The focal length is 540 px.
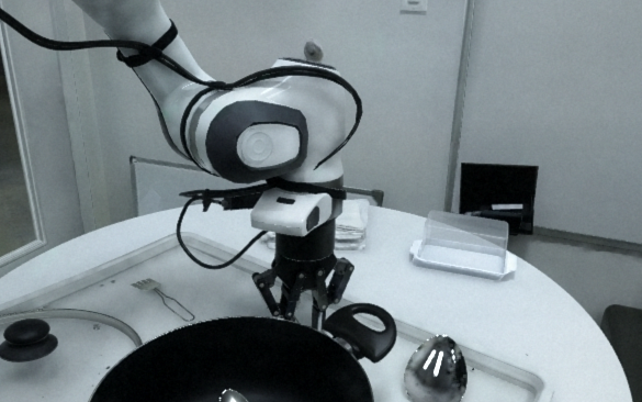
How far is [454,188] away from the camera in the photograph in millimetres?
1539

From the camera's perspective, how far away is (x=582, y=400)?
0.62 m

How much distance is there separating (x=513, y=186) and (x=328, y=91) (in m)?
1.03

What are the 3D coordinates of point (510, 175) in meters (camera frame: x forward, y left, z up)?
(1.458, -0.520, 0.069)

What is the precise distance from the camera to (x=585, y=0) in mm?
1272

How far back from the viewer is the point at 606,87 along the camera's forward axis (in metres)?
1.31

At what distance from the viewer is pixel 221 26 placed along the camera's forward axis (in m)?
1.67

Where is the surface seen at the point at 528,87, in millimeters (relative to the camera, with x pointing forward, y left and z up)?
(1380, -536, 291)

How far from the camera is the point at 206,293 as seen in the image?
2.670ft

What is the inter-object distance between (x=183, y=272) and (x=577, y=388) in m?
0.58

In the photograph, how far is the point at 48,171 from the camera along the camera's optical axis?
1814 millimetres

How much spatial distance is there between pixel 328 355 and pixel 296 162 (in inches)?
7.98

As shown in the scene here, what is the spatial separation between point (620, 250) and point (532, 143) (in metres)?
0.38

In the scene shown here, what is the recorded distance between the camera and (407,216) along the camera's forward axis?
3.672 ft
